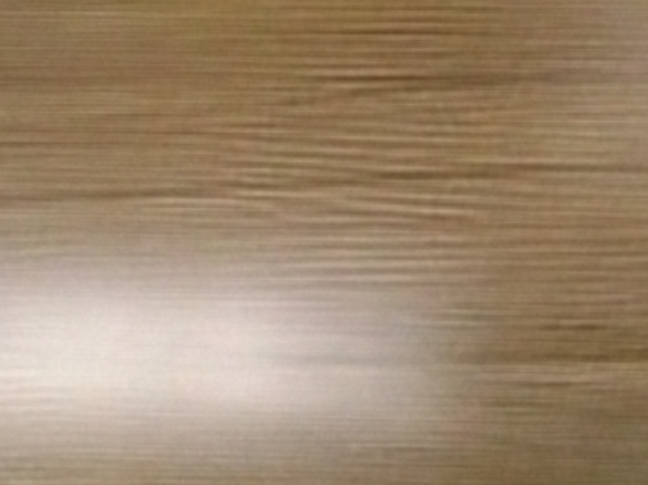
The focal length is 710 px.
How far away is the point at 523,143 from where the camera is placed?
26.4 centimetres

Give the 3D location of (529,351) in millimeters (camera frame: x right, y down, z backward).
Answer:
(73, 39, -253)

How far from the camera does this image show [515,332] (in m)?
0.254

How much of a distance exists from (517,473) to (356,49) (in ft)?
0.539

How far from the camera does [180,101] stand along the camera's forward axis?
0.268 meters

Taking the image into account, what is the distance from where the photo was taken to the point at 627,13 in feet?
0.888

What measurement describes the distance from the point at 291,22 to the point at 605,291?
152 mm

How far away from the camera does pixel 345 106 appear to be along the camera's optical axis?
0.267 m

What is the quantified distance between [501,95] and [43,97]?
17.1cm

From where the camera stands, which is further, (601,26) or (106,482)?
(601,26)

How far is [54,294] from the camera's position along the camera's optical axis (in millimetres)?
258

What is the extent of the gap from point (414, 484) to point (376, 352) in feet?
0.156

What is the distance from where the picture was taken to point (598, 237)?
258 millimetres

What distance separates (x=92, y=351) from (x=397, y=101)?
0.472 feet

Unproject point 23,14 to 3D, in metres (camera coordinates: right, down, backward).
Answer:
(-0.114, -0.087, -0.274)

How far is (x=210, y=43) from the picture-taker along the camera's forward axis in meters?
0.271

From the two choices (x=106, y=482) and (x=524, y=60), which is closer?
(x=106, y=482)

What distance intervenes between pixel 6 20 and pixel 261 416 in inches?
6.99

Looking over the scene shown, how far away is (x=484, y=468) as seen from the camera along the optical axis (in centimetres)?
24.7

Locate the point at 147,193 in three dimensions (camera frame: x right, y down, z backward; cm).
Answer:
(-6.5, -1.8, -26.3)
